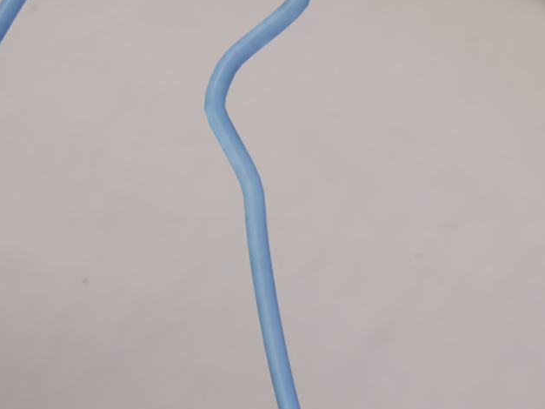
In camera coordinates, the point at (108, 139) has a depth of 94.9 centimetres.
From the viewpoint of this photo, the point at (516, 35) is 96.4 centimetres away.
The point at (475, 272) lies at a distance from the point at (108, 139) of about 10.2 centimetres.
